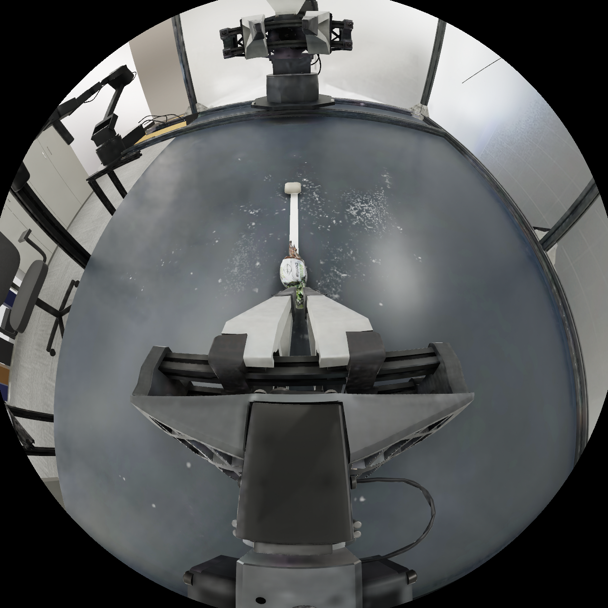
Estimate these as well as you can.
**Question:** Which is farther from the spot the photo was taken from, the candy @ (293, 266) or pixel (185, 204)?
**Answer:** pixel (185, 204)

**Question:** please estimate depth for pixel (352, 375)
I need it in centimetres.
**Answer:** 8

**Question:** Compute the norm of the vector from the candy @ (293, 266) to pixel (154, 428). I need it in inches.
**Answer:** 7

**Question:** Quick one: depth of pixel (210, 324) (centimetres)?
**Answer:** 17

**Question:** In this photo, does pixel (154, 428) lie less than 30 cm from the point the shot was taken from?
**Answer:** yes

